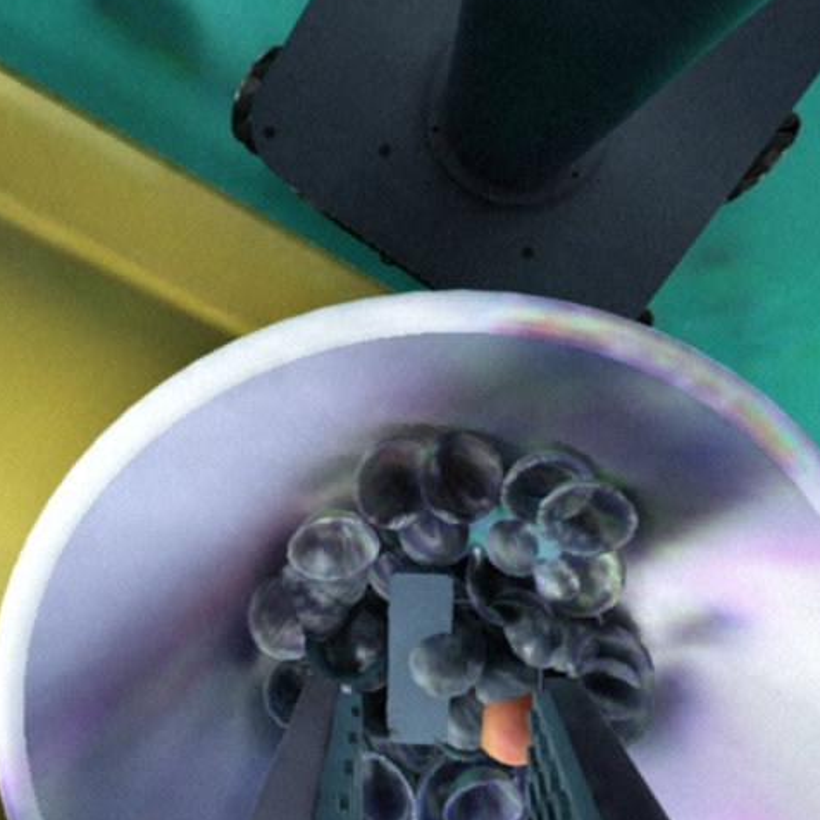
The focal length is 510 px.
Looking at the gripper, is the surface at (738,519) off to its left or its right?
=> Measured against the claw, the surface at (738,519) lies right.
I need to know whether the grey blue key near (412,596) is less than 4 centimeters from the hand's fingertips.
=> Yes
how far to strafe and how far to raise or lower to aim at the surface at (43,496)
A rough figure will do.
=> Depth aside, aligning with the surface at (43,496) needs a move of 8 centimeters to the left and 2 centimeters up.
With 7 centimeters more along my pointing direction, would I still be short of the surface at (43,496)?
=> No
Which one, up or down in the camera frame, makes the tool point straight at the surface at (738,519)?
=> In the wrist camera frame, the gripper points at the surface at (738,519) by going up.
